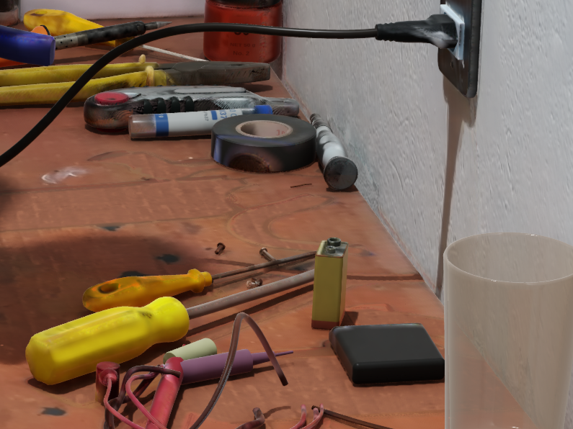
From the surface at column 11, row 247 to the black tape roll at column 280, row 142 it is 0.23 meters.
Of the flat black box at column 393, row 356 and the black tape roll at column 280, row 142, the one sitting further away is the black tape roll.
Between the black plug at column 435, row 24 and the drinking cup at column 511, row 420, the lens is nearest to the drinking cup.
